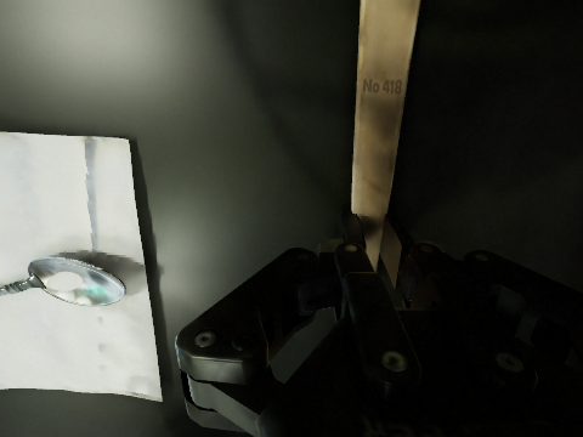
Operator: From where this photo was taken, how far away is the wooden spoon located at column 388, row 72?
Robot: 13.7 cm
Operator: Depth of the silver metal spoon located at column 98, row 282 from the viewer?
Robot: 18.1 cm
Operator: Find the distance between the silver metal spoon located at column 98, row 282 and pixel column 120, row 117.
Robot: 8.7 cm
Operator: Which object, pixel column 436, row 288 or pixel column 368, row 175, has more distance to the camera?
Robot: Pixel column 368, row 175
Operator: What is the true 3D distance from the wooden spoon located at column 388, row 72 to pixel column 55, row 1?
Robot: 13.4 cm
